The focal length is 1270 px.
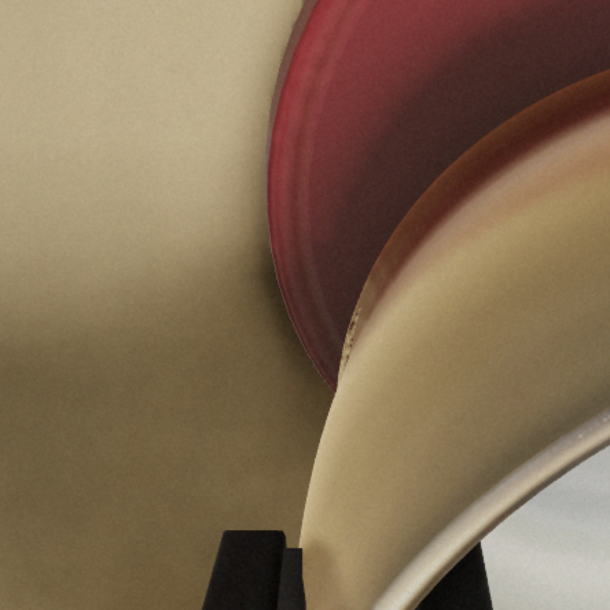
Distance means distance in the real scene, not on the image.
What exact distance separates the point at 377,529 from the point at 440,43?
0.068 meters

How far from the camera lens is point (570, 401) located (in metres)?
0.068

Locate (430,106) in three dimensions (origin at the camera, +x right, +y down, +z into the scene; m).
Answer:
(0.013, -0.020, 0.134)

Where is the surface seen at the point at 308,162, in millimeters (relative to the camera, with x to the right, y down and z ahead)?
(0, -15, 136)

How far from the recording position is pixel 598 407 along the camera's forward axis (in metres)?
0.067

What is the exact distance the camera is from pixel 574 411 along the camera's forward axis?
68 millimetres

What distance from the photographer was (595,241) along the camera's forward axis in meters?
0.076

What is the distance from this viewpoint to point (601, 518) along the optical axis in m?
0.142

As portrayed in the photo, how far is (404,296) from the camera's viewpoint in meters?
0.093

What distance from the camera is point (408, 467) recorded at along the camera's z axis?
7.6 cm

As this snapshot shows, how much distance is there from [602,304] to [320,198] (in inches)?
2.74

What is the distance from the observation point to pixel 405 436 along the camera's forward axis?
0.255ft

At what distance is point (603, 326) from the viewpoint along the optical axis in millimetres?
70

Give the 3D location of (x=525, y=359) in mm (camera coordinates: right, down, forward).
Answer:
(13, 3, 73)
